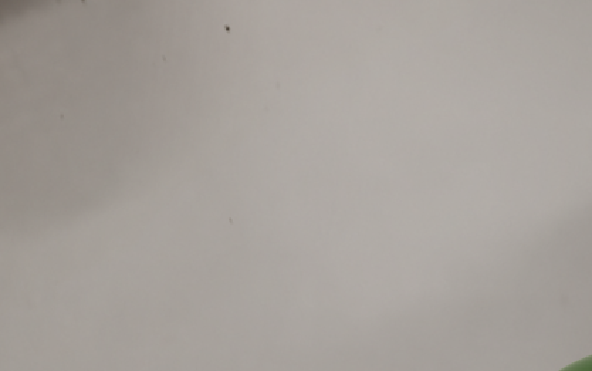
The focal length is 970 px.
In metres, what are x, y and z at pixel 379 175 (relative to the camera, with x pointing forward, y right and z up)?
(0.215, 0.018, 0.002)

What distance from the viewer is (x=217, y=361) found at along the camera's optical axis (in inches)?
8.31

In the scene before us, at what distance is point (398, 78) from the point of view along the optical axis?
21.8 cm

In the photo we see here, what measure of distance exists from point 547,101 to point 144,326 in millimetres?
101

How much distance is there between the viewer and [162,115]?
220mm

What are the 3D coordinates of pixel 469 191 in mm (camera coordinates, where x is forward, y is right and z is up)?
(214, 38, -1)

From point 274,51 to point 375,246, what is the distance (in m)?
0.05

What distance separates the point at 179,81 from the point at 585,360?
13.3cm

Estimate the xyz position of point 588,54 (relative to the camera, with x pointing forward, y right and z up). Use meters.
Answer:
(0.217, 0.064, 0.029)

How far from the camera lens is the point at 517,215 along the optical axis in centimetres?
21.2

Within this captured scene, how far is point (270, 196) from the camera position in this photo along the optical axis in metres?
0.22

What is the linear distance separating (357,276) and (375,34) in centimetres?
5.4

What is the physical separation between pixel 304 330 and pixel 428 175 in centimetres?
4.3

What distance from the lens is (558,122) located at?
0.21 metres

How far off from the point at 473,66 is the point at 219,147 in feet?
0.19

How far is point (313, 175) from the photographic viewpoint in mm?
216

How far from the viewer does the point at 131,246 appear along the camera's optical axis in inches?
8.50

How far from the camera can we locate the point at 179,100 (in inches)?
8.67
